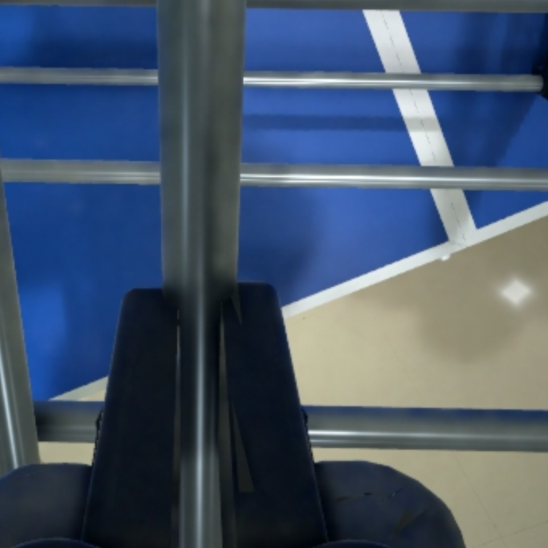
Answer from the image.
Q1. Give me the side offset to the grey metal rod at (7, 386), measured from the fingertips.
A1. left by 1.3 inches

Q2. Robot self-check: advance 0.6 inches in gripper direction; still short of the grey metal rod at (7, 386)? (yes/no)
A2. yes

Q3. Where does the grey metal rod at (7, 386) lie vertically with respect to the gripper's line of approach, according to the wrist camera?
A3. down by 1.1 inches

